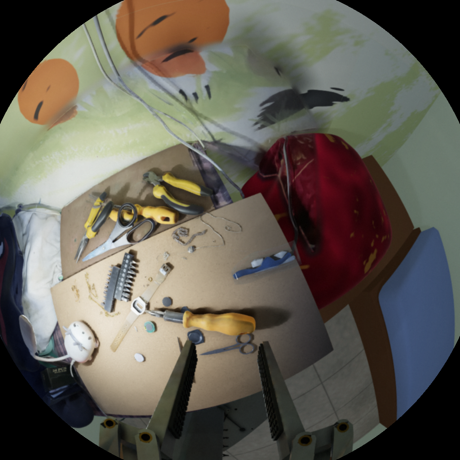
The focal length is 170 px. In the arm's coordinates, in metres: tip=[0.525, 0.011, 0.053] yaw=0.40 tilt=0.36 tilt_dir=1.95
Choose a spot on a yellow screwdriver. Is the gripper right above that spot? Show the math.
Yellow screwdriver: at (247, 324)
Going straight down, the gripper lands at: (227, 319)
Error right in the picture ≈ 0.028 m
Error up in the picture ≈ -0.008 m
Picture right, in the arm's axes = (cos(yaw), sin(yaw)) = (cos(0.40), sin(0.40)) = (0.921, 0.389)
Picture up, in the arm's axes = (-sin(yaw), cos(yaw)) = (-0.389, 0.921)
Move = error right × picture right + error up × picture up = 0.028 × (0.921, 0.389) + (-0.008) × (-0.389, 0.921) = (0.029, 0.004) m
Target = tip + move = (0.525, 0.011) + (0.029, 0.004) = (0.554, 0.015) m
Length of the move = √(0.029² + 0.004²) = 0.029 m
Lined up (within 0.02 m)? 0.029 ≥ 0.02, so no
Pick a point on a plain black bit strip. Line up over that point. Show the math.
Plain black bit strip: at (114, 273)
Going straight down, the gripper lands at: (227, 319)
Error right in the picture ≈ -0.203 m
Error up in the picture ≈ 0.057 m
Picture right, in the arm's axes = (cos(yaw), sin(yaw)) = (cos(0.40), sin(0.40)) = (0.921, 0.389)
Picture up, in the arm's axes = (-sin(yaw), cos(yaw)) = (-0.389, 0.921)
Move = error right × picture right + error up × picture up = -0.203 × (0.921, 0.389) + 0.057 × (-0.389, 0.921) = (-0.209, -0.026) m
Target = tip + move = (0.525, 0.011) + (-0.209, -0.026) = (0.316, -0.015) m
Length of the move = √((-0.209)² + (-0.026)²) = 0.211 m
Lined up already (within 0.02 m)? 0.211 ≥ 0.02, so no
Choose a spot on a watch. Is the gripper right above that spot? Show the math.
Watch: at (144, 302)
Going straight down, the gripper lands at: (227, 319)
Error right in the picture ≈ -0.140 m
Error up in the picture ≈ 0.013 m
Picture right, in the arm's axes = (cos(yaw), sin(yaw)) = (cos(0.40), sin(0.40)) = (0.921, 0.389)
Picture up, in the arm's axes = (-sin(yaw), cos(yaw)) = (-0.389, 0.921)
Move = error right × picture right + error up × picture up = -0.140 × (0.921, 0.389) + 0.013 × (-0.389, 0.921) = (-0.134, -0.042) m
Target = tip + move = (0.525, 0.011) + (-0.134, -0.042) = (0.391, -0.031) m
Length of the move = √((-0.134)² + (-0.042)²) = 0.140 m
Lined up (within 0.02 m)? 0.140 ≥ 0.02, so no
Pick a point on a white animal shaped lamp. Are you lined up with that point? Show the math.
White animal shaped lamp: at (85, 341)
Going straight down, the gripper lands at: (227, 319)
Error right in the picture ≈ -0.264 m
Error up in the picture ≈ -0.084 m
Picture right, in the arm's axes = (cos(yaw), sin(yaw)) = (cos(0.40), sin(0.40)) = (0.921, 0.389)
Picture up, in the arm's axes = (-sin(yaw), cos(yaw)) = (-0.389, 0.921)
Move = error right × picture right + error up × picture up = -0.264 × (0.921, 0.389) + (-0.084) × (-0.389, 0.921) = (-0.210, -0.180) m
Target = tip + move = (0.525, 0.011) + (-0.210, -0.180) = (0.315, -0.169) m
Length of the move = √((-0.210)² + (-0.180)²) = 0.277 m
Lined up (within 0.02 m)? 0.277 ≥ 0.02, so no
